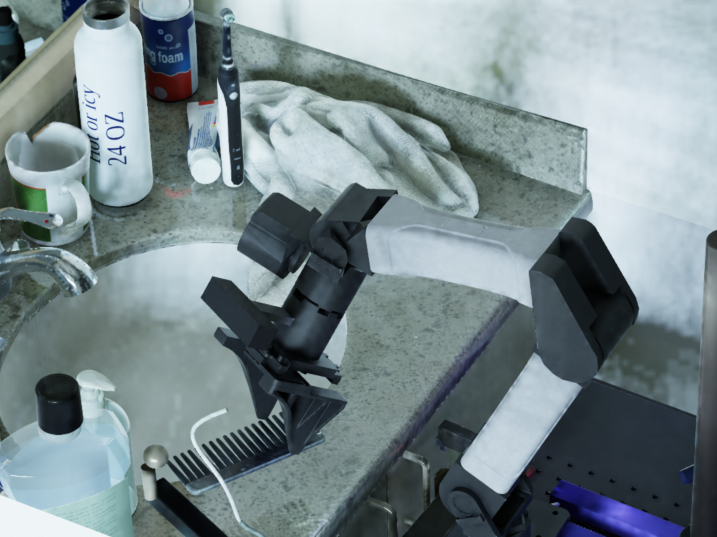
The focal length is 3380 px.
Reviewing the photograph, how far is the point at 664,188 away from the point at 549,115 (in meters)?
0.151

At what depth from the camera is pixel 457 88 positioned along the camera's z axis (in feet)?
12.411

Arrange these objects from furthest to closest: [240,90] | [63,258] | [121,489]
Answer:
[240,90] → [63,258] → [121,489]

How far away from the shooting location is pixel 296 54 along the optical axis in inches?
152.11

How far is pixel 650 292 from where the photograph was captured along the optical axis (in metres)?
3.811

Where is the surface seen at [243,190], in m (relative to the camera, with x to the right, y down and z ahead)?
(-0.128, -0.087, 3.781)

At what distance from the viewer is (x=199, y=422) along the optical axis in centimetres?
290.7

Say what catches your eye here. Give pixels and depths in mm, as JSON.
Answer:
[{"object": "chipped mug", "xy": [59, 168], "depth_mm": 3731}, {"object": "can", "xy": [164, 54], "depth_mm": 3864}, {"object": "tall white bottle", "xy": [121, 63], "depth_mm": 3621}, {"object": "black comb", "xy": [267, 455], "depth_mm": 3340}]

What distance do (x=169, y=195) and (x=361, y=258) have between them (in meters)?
0.617

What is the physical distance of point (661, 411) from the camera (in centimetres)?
363.0

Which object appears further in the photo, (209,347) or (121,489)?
(209,347)

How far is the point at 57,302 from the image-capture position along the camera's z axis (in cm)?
367.8

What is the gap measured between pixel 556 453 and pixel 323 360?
38.0cm

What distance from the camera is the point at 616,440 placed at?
3595 millimetres

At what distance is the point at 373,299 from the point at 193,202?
264 mm

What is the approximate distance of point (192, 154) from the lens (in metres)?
3.793

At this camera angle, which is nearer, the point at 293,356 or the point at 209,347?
the point at 293,356

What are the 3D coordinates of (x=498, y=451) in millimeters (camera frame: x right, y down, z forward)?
(135, 177, 3275)
